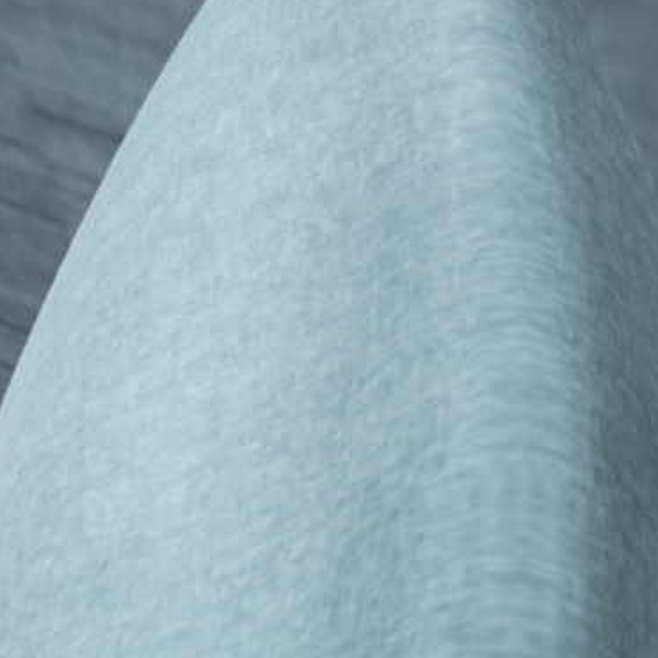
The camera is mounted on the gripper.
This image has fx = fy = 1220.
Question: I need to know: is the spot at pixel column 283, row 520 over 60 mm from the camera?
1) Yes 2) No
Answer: 1

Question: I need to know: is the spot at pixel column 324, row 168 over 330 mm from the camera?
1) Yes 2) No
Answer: 2

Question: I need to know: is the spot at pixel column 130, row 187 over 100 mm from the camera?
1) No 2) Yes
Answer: 2

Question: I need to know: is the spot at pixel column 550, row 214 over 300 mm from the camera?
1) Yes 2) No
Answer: 2

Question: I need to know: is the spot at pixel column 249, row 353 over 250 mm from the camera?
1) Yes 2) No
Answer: 2

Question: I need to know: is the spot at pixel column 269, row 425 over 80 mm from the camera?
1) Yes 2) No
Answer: 1

